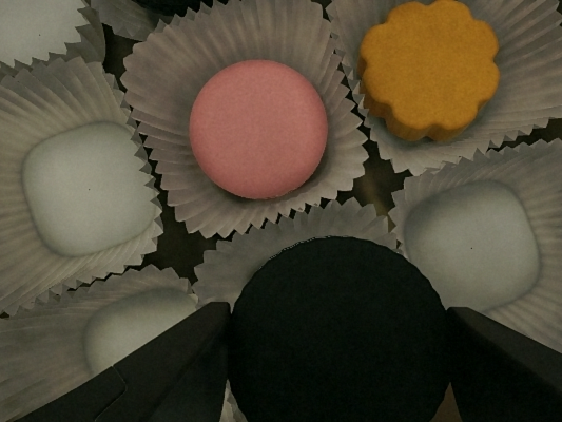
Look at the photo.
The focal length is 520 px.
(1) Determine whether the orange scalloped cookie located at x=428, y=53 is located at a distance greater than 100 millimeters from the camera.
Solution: yes
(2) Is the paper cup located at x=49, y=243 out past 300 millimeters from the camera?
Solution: no
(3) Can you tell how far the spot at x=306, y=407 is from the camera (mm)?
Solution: 104 millimeters
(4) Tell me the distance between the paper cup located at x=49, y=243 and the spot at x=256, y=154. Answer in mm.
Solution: 76 millimeters
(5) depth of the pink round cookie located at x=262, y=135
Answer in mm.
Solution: 151 millimeters
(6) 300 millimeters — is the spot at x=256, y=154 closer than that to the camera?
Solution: yes
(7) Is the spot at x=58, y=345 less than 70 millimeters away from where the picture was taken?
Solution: no
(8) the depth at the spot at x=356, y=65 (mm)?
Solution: 166 millimeters
